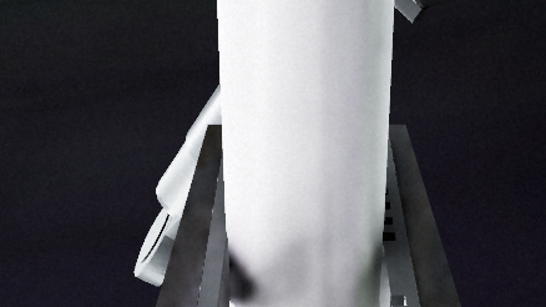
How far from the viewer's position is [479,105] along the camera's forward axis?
3.860ft

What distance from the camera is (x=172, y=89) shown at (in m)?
1.237

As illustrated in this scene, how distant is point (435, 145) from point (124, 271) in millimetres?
498

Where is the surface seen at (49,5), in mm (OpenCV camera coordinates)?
(-363, -241, 1287)

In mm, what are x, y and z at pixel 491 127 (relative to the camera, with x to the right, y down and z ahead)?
(328, -38, 1169)

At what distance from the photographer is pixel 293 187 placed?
4.33 inches

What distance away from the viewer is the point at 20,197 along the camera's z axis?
124.8cm

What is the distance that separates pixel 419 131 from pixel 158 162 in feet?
1.317

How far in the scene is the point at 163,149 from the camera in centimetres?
122.3

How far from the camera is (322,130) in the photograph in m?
0.106

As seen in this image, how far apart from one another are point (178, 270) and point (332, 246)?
2.3 cm

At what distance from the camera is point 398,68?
1.201 m

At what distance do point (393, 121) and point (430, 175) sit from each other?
0.098 m

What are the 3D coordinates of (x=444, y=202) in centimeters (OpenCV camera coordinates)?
(25.1, 7.2, 115.0)

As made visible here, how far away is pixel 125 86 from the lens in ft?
4.127

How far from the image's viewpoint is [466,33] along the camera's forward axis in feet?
3.972
